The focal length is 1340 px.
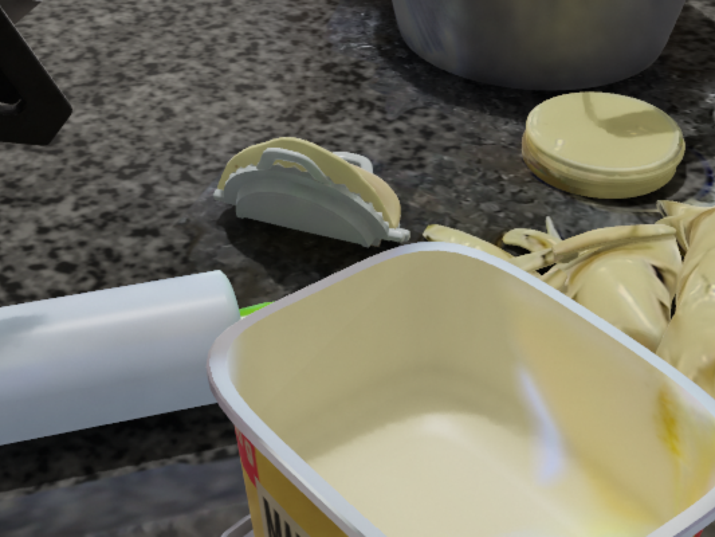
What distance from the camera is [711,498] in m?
0.32

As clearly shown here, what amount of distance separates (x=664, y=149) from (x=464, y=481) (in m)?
0.27

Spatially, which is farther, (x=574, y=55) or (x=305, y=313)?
(x=574, y=55)

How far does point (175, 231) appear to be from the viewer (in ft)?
1.93

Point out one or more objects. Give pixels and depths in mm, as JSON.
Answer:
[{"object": "yellow dough round", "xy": [621, 129], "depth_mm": 637}, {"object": "white plastic pastry mold", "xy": [332, 212], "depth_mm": 553}]

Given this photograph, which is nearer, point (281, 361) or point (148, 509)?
point (281, 361)

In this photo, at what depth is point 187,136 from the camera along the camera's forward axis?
657 mm

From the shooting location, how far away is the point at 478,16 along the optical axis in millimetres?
673

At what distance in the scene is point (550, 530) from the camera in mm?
387

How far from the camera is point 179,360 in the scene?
1.523 ft

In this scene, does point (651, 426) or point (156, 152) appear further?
point (156, 152)

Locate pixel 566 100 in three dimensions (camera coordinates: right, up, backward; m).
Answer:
(0.103, 0.083, -0.660)

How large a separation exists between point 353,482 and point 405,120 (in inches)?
12.09

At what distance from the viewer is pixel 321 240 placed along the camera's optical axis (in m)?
0.59

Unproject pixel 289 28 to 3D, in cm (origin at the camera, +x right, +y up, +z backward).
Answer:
(-3.9, 13.6, -75.8)

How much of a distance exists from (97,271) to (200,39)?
0.730 ft

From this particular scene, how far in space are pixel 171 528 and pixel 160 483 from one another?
21 millimetres

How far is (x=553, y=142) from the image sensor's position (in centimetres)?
62.5
